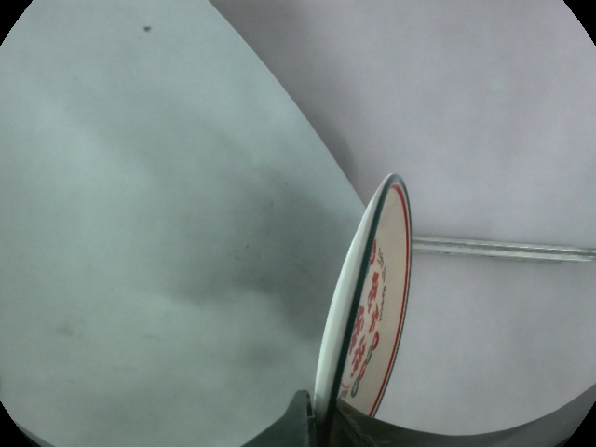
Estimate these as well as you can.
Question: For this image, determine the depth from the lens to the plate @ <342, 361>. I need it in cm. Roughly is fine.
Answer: 6 cm

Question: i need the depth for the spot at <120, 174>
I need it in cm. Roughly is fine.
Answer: 7 cm

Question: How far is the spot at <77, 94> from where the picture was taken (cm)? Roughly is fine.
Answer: 5 cm

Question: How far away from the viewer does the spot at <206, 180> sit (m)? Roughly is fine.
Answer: 0.11 m

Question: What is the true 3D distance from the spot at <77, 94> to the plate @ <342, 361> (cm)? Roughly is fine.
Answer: 13 cm

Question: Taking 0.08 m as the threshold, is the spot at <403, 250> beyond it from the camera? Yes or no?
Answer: yes

